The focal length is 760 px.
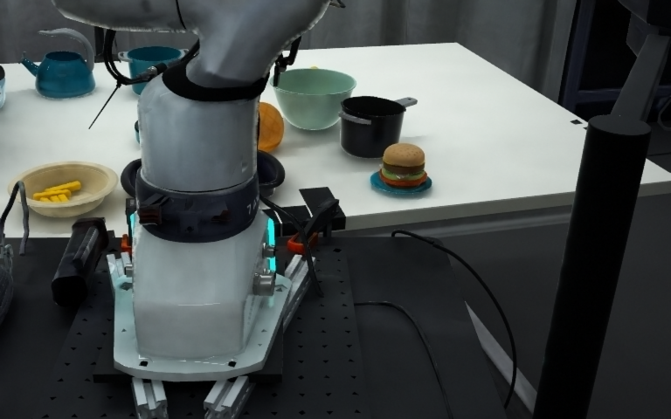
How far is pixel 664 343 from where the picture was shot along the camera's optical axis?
2.22 meters

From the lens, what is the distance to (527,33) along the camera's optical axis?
260.2 cm

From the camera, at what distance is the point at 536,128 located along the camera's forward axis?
1539 mm

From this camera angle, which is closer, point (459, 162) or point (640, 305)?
point (459, 162)

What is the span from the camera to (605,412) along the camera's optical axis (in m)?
1.95

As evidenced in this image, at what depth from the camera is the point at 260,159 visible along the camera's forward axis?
4.273ft

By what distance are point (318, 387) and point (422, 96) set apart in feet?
3.51

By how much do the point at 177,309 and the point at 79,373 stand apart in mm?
134

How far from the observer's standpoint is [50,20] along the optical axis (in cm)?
195.7

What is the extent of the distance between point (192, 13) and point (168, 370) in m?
0.32

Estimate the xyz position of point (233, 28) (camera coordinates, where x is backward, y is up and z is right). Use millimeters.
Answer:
(-643, 152, -86)

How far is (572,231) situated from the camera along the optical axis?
0.46 metres

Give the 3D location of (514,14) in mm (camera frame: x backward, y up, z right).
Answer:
(-2517, 643, 588)

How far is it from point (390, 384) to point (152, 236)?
0.27m

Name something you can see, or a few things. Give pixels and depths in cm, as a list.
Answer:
- blue kettle (53,67): 157.8 cm
- toy hamburger (408,161): 122.0 cm
- black saucepan (367,121): 131.9 cm

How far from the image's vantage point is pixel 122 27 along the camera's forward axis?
0.67m

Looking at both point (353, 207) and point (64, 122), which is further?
point (64, 122)

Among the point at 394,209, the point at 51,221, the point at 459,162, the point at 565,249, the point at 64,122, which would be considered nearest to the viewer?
the point at 565,249
